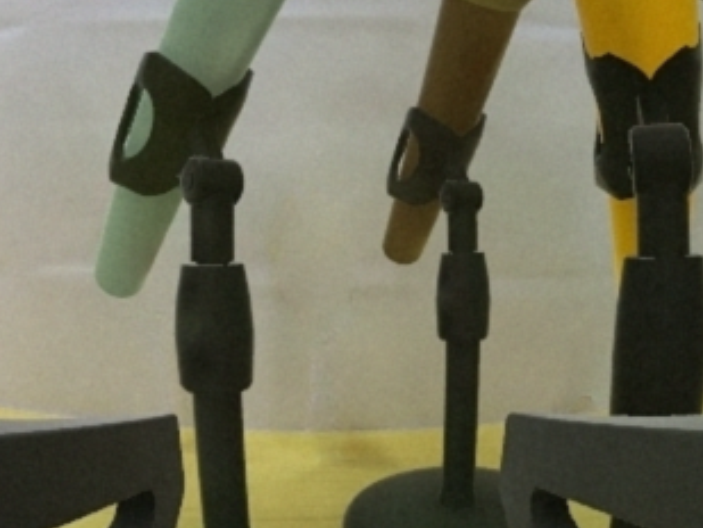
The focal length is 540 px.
<question>Compute the depth difference, the spot at pixel [201, 438] minus the spot at pixel [633, 60].</question>
<answer>4.7 centimeters</answer>
<question>How far is the spot at pixel [633, 60] away from the black microphone stand seen at [647, 165]?</question>
<answer>2.8 centimeters</answer>
<question>Let me know the depth of the black microphone stand seen at [647, 165].</question>
<answer>10.3 centimeters</answer>
<question>Tell me the distance from the viewpoint to the spot at pixel [478, 335].</question>
<answer>22.9 centimeters</answer>
<question>Does the spot at pixel [201, 12] appear closer to the camera than the spot at pixel [660, 520] in this picture?</question>
<answer>No</answer>
<question>What depth does the camera see the spot at pixel [617, 390] at?</question>
<answer>11.0 centimeters</answer>
<question>At what distance from the camera does the spot at pixel [638, 333] appear?</question>
<answer>10.4 centimeters</answer>
<question>Next, the distance between the spot at pixel [201, 12] and the spot at pixel [660, 520].</question>
<answer>15.6 centimeters</answer>
